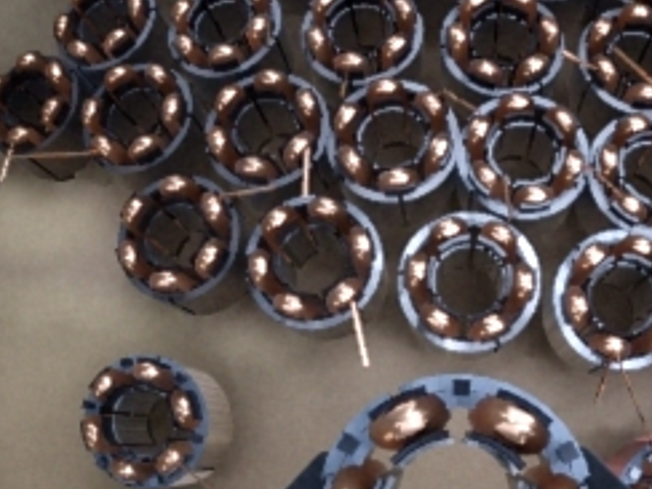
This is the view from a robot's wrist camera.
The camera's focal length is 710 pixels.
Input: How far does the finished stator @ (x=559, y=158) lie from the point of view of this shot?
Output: 182 mm
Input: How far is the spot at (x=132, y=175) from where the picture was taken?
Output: 208 mm
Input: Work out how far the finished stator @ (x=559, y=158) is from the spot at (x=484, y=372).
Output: 66 mm
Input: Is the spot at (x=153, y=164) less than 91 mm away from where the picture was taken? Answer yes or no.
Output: no
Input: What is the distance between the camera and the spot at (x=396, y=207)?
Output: 195 mm
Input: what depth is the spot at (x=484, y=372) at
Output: 202 mm
